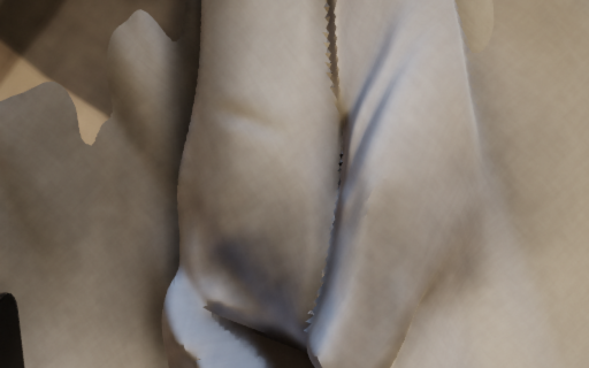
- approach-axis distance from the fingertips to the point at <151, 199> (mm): 29
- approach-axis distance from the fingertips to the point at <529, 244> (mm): 34
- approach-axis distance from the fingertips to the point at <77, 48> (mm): 33
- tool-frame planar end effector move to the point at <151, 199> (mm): 32 left and 12 up
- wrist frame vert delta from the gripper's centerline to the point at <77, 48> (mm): 43 up
